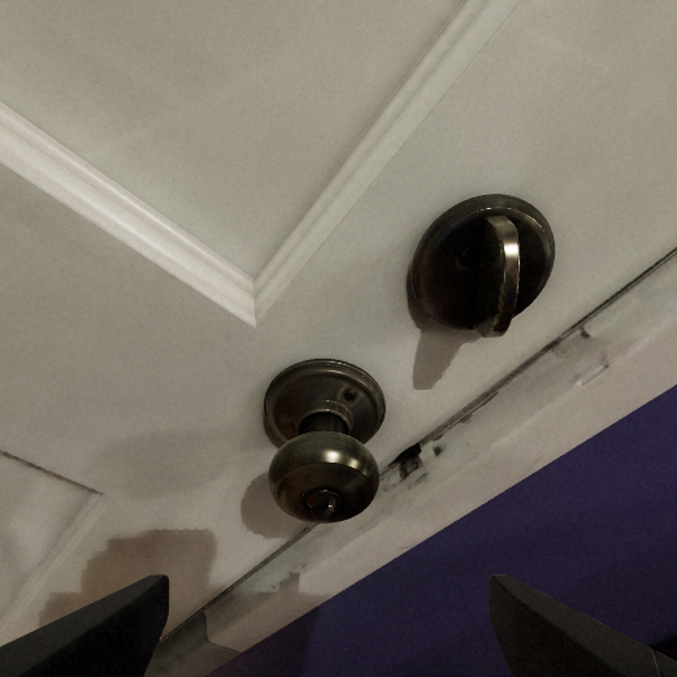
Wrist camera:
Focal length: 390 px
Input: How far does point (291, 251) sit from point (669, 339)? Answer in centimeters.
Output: 17.6 cm
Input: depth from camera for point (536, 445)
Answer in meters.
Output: 0.208 m
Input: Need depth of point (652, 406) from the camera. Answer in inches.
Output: 8.6 in
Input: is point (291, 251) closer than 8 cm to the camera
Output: no
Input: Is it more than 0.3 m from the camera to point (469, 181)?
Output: no
